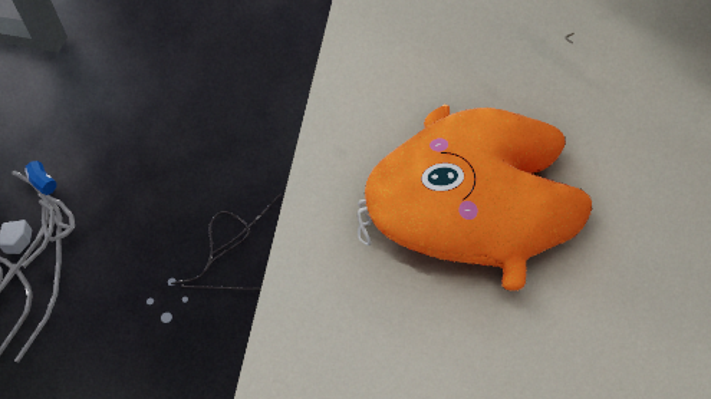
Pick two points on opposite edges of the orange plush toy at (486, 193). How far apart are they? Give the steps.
Physical size ≈ 10.4 cm
Opposite edges: (382, 159), (584, 225)
Size in pixels = sqrt((584 - 382)^2 + (225 - 159)^2) = 213 px
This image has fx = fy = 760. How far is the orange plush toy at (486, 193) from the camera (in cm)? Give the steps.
Distance = focal length * physical size / size in pixels = 760 * 10.4 / 213 = 37.1 cm
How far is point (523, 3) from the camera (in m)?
0.485
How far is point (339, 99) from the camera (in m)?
0.452
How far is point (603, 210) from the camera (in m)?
0.397
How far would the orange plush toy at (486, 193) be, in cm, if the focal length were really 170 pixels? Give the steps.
Distance = focal length * physical size / size in pixels = 170 * 10.4 / 213 = 8.3 cm
